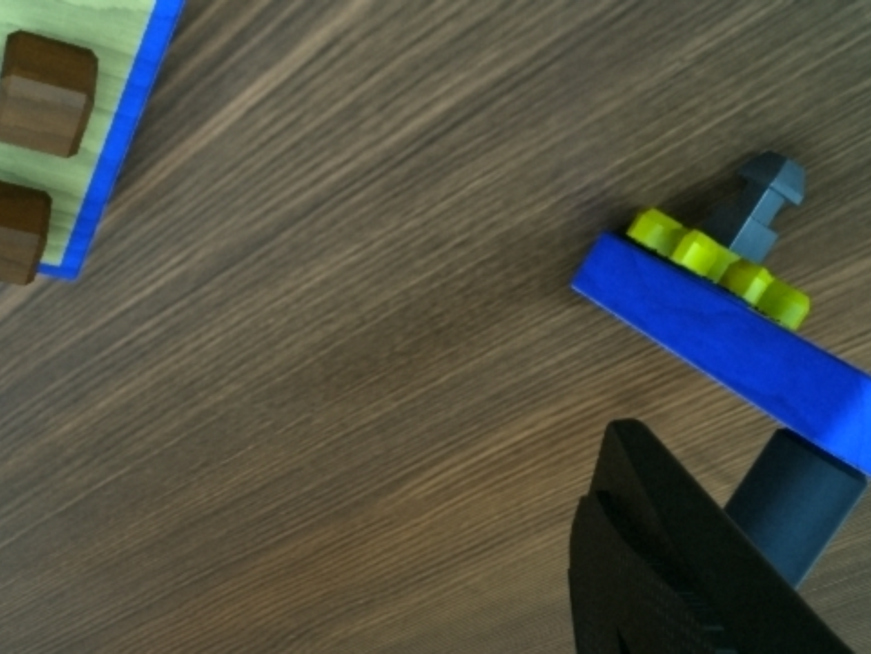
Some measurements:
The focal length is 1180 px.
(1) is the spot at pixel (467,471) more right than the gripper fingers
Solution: Yes.
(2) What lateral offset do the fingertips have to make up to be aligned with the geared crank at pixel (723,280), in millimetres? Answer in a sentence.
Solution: The TCP must translate sideways to align with the geared crank at pixel (723,280), by 79 millimetres to the right.
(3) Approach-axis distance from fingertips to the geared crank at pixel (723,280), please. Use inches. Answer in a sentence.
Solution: The forward offset of the geared crank at pixel (723,280) from the gripper's fingertips along the gripper's pointing direction is 3.3 inches.
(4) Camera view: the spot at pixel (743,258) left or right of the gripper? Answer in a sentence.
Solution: The side of the gripper that the spot at pixel (743,258) is on is the right.
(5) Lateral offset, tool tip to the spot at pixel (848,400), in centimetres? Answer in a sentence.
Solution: The lateral move that lines the hand up with the spot at pixel (848,400) is 8.7 centimetres to the right.
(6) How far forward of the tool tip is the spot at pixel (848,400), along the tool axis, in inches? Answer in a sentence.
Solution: In the gripper's forward direction, the gap from the tips to the spot at pixel (848,400) measures 1.9 inches.
